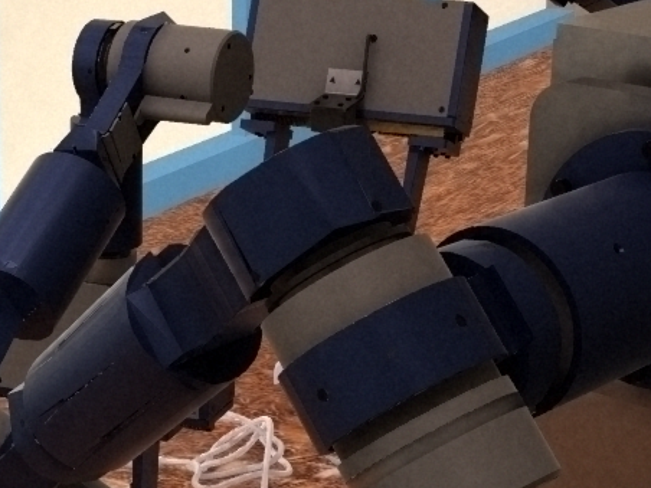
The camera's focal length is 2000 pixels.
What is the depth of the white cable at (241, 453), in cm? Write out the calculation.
Real size ≈ 6.7 cm
Endpoints: (193, 485), (273, 433)
Size in pixels = √((273 − 193)² + (485 − 433)²) = 95 px
Depth = focal length × real size ÷ size in pixels = 2000 × 6.7 ÷ 95 = 141.1 cm
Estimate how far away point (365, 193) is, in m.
0.75
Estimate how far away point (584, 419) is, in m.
0.99
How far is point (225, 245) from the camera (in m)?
0.77
